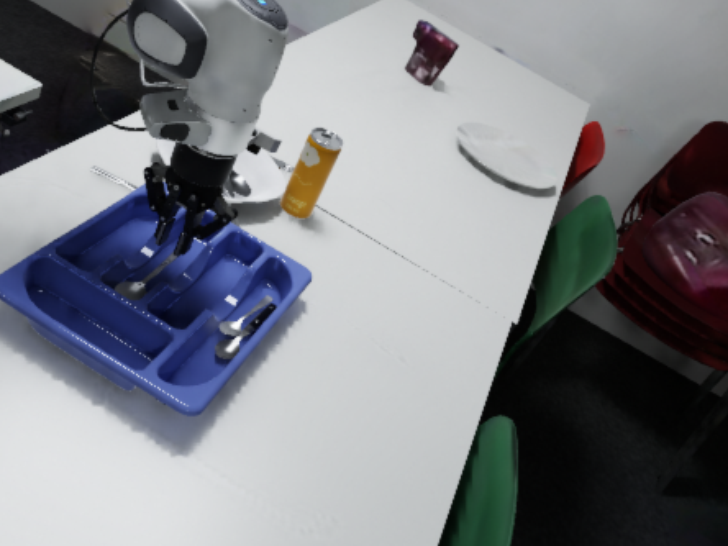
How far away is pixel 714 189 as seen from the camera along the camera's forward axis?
2422 millimetres

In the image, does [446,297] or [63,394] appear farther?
[446,297]

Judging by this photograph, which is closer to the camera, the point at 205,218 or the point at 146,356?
the point at 146,356

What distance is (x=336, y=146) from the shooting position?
1224 millimetres

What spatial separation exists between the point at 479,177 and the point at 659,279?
72.2 centimetres

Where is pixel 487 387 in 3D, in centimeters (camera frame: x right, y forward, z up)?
(18.0, 115.4, -16.6)

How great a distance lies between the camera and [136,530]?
754 mm

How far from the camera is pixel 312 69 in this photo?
1.802 metres

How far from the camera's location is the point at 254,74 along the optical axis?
2.730 feet

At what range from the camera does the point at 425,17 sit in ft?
8.297

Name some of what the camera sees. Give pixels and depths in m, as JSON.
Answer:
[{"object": "orange drink can", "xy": [302, 189], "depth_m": 1.252}, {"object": "white plate", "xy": [477, 138], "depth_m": 1.867}, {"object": "blue cutlery tray", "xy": [158, 340], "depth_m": 0.911}]

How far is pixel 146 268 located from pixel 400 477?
43.0 cm

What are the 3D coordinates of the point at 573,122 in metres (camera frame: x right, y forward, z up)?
(0.613, 2.291, 0.445)

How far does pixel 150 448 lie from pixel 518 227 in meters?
0.992

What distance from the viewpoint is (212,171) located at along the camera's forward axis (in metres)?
0.908

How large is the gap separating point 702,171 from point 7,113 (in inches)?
78.80

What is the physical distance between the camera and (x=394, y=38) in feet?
7.307

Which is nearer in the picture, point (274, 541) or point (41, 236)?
point (274, 541)
